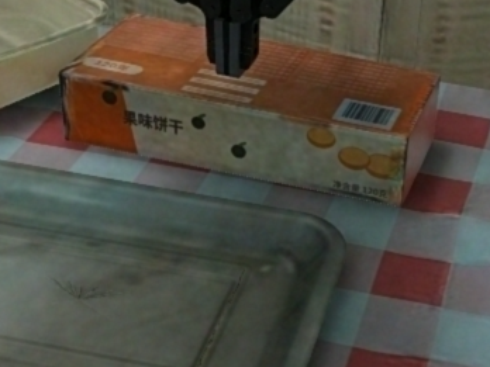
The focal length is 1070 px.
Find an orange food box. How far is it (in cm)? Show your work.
Position in the image: (102, 89)
Edge pixels: (62, 69), (432, 143)
Apparent size = √((432 - 62)² + (143 - 69)²) = 377 px
True size ≈ 23.4 cm
Depth = focal length · true size / apparent size = 1070 · 23.4 / 377 = 66.4 cm
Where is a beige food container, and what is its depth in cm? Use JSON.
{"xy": [2, 27], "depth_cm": 80.8}
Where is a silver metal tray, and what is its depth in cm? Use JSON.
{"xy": [121, 356], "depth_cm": 52.1}
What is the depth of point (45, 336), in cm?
52.9
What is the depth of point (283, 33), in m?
0.942
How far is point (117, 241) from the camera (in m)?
0.598
